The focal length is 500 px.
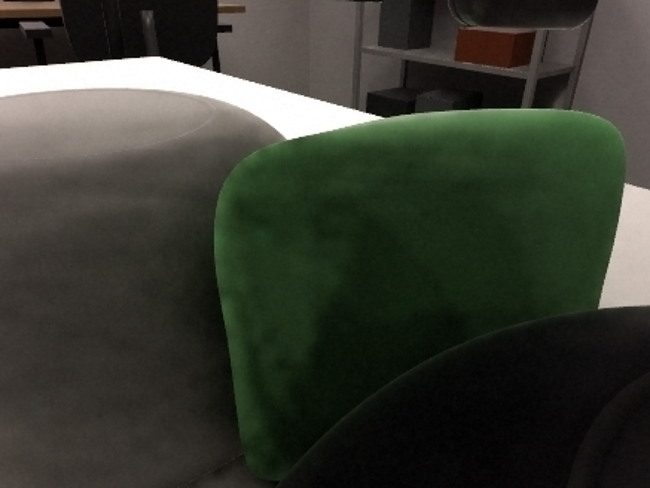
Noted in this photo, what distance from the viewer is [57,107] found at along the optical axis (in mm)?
162

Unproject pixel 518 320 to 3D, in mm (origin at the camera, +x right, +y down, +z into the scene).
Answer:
(47, 18, 120)

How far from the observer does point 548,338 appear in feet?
0.215

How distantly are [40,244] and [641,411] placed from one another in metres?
0.104

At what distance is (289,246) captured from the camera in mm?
96

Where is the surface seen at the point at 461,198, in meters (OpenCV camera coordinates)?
(0.029, -0.009, 0.104)

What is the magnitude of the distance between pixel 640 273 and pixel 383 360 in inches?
6.16

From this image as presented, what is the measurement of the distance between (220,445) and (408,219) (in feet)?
0.231

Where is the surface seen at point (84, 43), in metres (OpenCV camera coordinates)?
(-0.709, -0.589, 1.476)

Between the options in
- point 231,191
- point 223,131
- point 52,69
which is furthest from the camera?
point 52,69

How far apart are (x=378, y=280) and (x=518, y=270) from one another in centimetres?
3.5

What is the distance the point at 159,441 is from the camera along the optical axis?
0.111 m

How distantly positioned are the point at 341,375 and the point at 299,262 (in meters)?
0.029

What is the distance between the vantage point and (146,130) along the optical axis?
0.140 meters

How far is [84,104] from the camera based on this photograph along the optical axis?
0.166 m

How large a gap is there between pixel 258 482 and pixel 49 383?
5.2 centimetres

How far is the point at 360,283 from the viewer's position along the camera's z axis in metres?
0.103

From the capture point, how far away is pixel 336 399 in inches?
4.34

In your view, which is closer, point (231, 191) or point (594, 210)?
point (231, 191)

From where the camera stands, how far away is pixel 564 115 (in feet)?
0.372

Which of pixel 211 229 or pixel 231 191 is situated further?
pixel 211 229

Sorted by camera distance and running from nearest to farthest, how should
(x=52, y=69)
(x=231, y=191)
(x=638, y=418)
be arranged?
(x=638, y=418)
(x=231, y=191)
(x=52, y=69)

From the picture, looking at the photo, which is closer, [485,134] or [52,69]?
[485,134]
